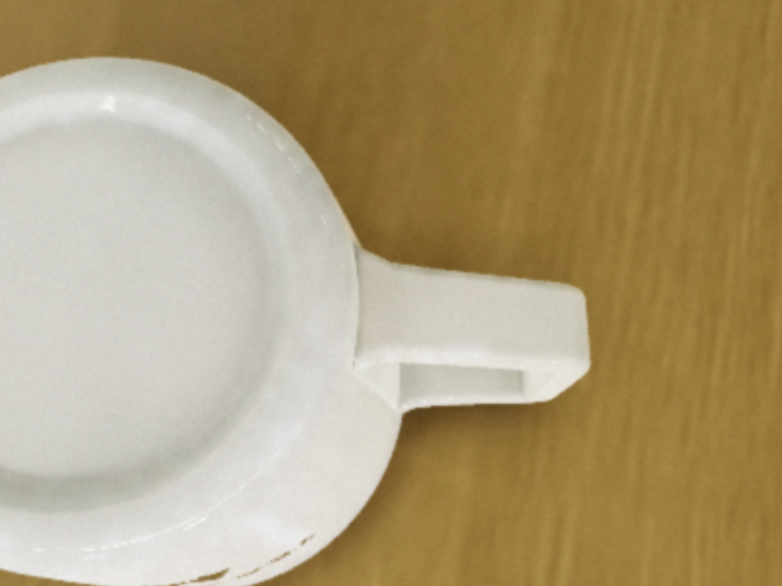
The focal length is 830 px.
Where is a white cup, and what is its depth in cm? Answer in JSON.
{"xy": [81, 306], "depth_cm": 11.4}
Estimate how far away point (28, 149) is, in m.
0.120
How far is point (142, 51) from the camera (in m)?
0.221
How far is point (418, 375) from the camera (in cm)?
18.3
